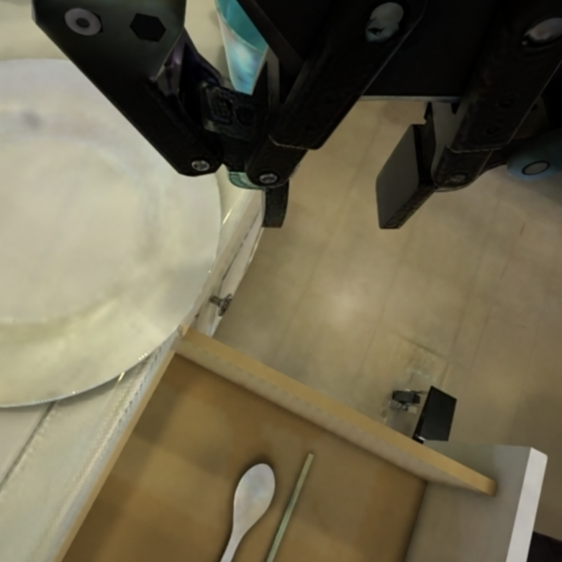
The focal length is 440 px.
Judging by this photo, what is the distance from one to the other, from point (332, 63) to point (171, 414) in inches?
15.84

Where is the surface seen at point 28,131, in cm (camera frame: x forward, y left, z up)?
(26.8, 16.0, 9.5)

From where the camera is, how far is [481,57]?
0.082m

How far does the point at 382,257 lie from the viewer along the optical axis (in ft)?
4.461

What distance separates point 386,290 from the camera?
4.362ft

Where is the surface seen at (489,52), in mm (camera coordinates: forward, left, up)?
(78, -35, 39)

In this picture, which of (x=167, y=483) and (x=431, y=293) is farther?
(x=431, y=293)

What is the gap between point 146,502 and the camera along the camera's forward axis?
0.398m

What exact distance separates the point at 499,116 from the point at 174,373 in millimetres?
395

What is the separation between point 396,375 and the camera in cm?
125.8

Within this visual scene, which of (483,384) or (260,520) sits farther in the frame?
(483,384)

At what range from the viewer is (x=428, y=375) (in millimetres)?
1277

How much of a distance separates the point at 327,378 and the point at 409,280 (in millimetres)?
395

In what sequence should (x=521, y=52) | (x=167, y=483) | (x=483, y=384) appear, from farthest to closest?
(x=483, y=384) > (x=167, y=483) > (x=521, y=52)

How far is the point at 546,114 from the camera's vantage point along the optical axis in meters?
0.120

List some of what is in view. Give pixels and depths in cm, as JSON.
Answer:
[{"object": "white utensil", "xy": [250, 504], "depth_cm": 41.2}]

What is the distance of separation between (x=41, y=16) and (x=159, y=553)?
0.432 m

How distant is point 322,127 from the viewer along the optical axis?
0.306 feet
